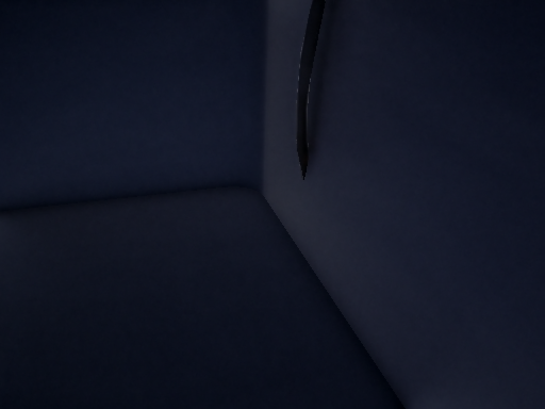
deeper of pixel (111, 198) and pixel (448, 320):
Pixel (111, 198).
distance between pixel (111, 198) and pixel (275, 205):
0.13 metres.
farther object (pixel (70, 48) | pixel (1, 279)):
Pixel (70, 48).
